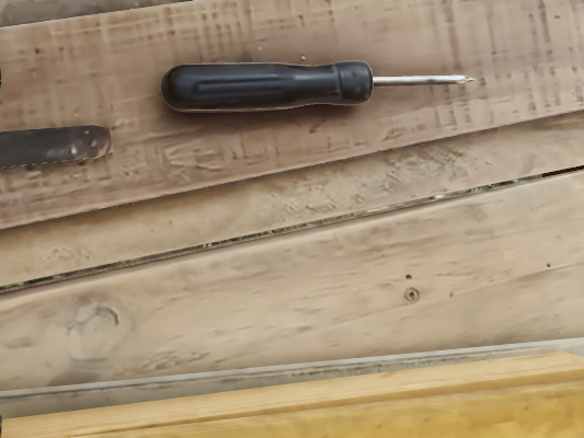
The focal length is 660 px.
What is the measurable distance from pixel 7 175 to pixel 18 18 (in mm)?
71

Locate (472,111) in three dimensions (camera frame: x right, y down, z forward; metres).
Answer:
(0.086, -0.051, 0.313)

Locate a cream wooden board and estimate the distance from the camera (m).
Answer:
(103,396), 0.277 m

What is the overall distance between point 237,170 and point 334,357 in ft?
0.337

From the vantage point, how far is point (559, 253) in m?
0.346

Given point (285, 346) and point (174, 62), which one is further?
point (285, 346)

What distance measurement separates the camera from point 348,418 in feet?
0.844

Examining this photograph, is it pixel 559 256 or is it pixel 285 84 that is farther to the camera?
pixel 559 256

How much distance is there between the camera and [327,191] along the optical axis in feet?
1.032

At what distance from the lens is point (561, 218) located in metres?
0.346

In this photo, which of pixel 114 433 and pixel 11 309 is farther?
pixel 11 309

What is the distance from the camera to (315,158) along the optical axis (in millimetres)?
294

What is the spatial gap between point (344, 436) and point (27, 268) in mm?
151

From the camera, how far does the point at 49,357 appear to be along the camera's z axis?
283 mm

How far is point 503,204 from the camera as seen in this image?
13.29 inches

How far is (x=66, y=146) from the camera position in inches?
10.43

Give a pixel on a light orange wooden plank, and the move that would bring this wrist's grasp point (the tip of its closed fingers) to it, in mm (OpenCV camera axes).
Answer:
[523, 371], offset (187, 59, 98)

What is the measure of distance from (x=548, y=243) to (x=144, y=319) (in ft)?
0.684

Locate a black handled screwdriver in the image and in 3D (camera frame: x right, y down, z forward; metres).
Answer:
(350,84), at (0.025, -0.057, 0.279)

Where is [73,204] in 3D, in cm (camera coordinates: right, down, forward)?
(-9.0, -0.6, 26.8)
